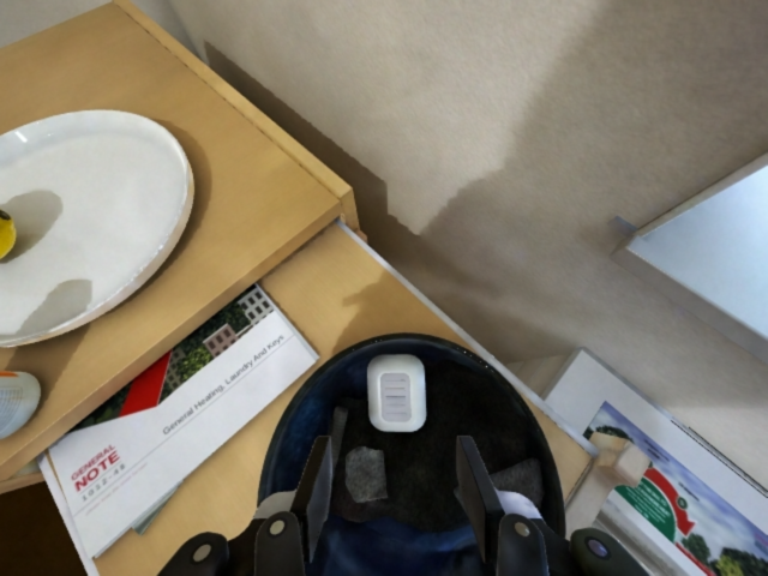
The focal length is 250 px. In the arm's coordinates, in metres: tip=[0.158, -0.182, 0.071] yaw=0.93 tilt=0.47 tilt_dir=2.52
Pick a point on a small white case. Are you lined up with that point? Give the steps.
Small white case: pixel (394, 371)
Going straight down, the gripper lands at: (392, 425)
Offset right in the image ≈ 0.002 m
Offset up in the image ≈ 0.038 m
Image right, in the arm's axes = (cos(yaw), sin(yaw)) = (cos(0.93), sin(0.93)) = (0.598, 0.802)
Image up, in the arm's axes = (-sin(yaw), cos(yaw)) = (-0.802, 0.598)
Move = offset right · image right + offset up · image up = 0.002 · (0.598, 0.802) + 0.038 · (-0.802, 0.598) = (-0.029, 0.024) m
New position = tip + move = (0.158, -0.182) + (-0.029, 0.024) = (0.129, -0.158) m
Distance to move = √((-0.029)² + 0.024²) = 0.038 m
Lined up (within 0.02 m)? 0.038 ≥ 0.02, so no
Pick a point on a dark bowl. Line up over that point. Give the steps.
Dark bowl: pixel (321, 387)
Going straight down, the gripper lands at: (392, 425)
Offset right in the image ≈ -0.053 m
Offset up in the image ≈ 0.026 m
Image right, in the arm's axes = (cos(yaw), sin(yaw)) = (cos(0.93), sin(0.93)) = (0.598, 0.802)
Image up, in the arm's axes = (-sin(yaw), cos(yaw)) = (-0.802, 0.598)
Move = offset right · image right + offset up · image up = -0.053 · (0.598, 0.802) + 0.026 · (-0.802, 0.598) = (-0.053, -0.027) m
New position = tip + move = (0.158, -0.182) + (-0.053, -0.027) = (0.105, -0.209) m
Distance to move = √((-0.053)² + (-0.027)²) = 0.059 m
Lined up to begin with (within 0.02 m)? 0.059 ≥ 0.02, so no
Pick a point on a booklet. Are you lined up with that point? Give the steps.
Booklet: pixel (153, 514)
Going straight down, the gripper lands at: (392, 425)
Offset right in the image ≈ -0.191 m
Offset up in the image ≈ -0.068 m
Image right, in the arm's axes = (cos(yaw), sin(yaw)) = (cos(0.93), sin(0.93)) = (0.598, 0.802)
Image up, in the arm's axes = (-sin(yaw), cos(yaw)) = (-0.802, 0.598)
Move = offset right · image right + offset up · image up = -0.191 · (0.598, 0.802) + (-0.068) · (-0.802, 0.598) = (-0.060, -0.194) m
New position = tip + move = (0.158, -0.182) + (-0.060, -0.194) = (0.098, -0.376) m
Distance to move = √((-0.060)² + (-0.194)²) = 0.203 m
Lined up (within 0.02 m)? 0.203 ≥ 0.02, so no
